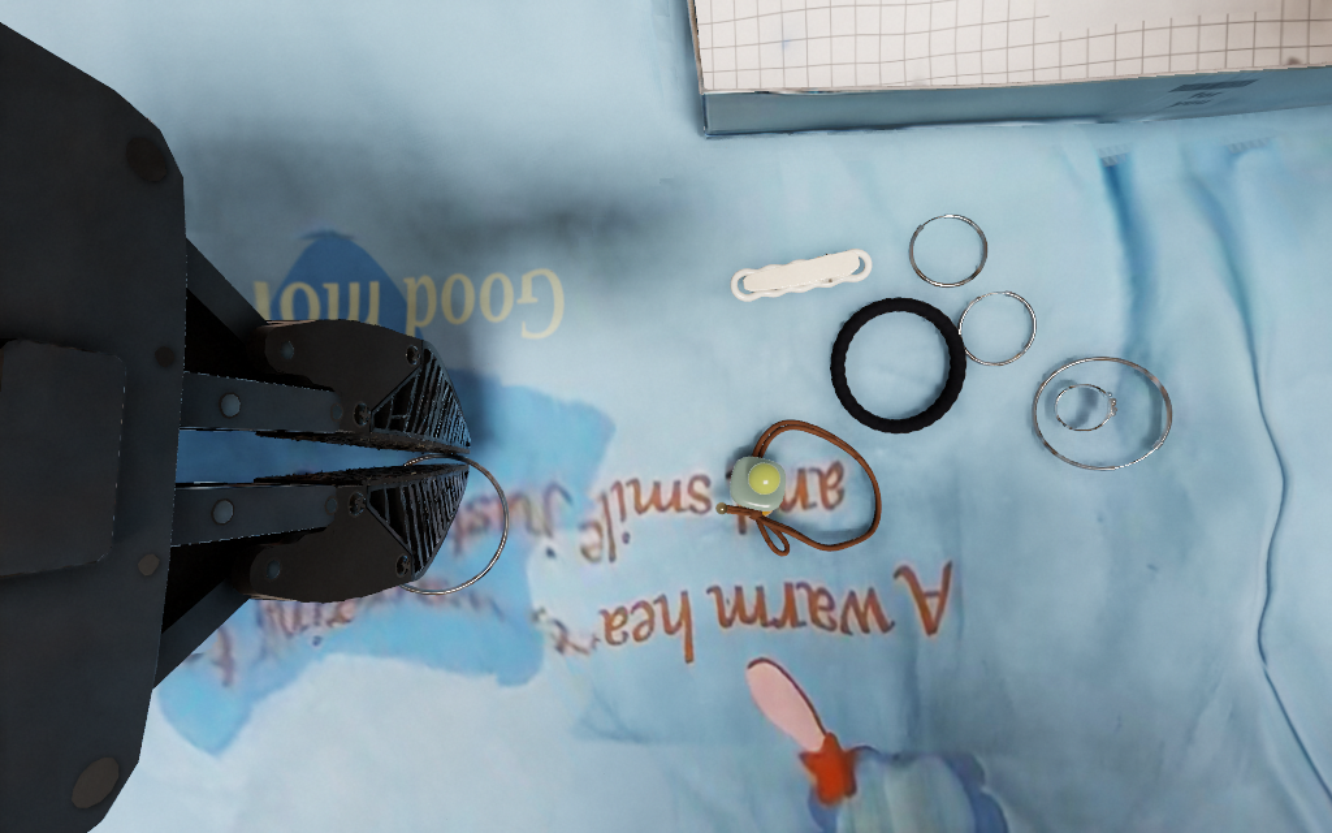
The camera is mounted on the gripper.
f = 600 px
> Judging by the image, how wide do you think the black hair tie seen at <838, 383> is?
Approximately 0.055 meters
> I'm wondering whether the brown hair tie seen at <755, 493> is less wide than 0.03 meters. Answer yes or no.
No
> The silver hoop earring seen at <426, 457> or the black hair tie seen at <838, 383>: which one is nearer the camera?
The silver hoop earring
